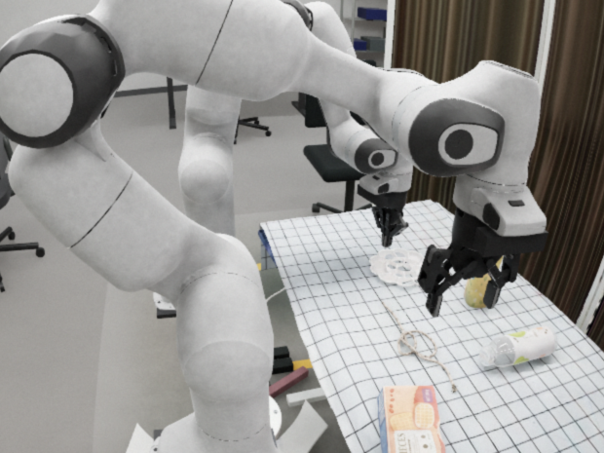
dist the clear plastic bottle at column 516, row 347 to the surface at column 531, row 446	0.2m
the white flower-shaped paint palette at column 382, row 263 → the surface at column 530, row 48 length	0.8m
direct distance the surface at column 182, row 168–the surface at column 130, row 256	0.5m
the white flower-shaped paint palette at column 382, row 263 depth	1.3m
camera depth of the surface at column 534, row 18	1.3m
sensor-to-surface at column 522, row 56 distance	1.3m
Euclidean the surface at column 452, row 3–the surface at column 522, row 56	0.3m
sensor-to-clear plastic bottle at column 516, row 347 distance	0.9m
